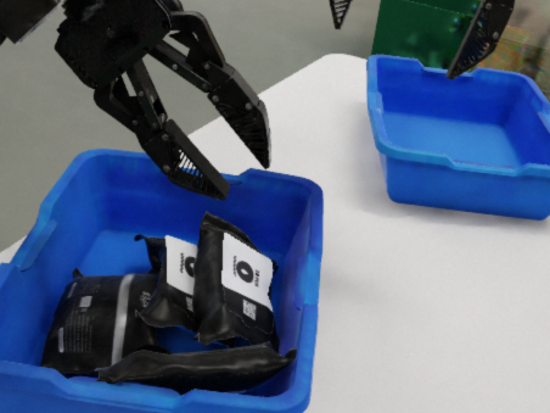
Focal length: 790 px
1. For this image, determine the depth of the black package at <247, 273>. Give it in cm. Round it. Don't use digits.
sixty-seven centimetres
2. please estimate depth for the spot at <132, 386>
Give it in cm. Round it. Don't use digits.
fifty-one centimetres
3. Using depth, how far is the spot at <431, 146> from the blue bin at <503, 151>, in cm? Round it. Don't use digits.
ten centimetres
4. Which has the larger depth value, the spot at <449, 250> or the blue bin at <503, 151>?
the blue bin at <503, 151>
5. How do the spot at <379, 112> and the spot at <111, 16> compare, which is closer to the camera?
the spot at <111, 16>
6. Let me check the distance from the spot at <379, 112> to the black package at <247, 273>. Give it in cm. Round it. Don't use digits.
thirty-four centimetres
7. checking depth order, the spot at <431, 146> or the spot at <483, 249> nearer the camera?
the spot at <483, 249>
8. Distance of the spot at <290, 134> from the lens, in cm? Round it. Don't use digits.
one hundred four centimetres
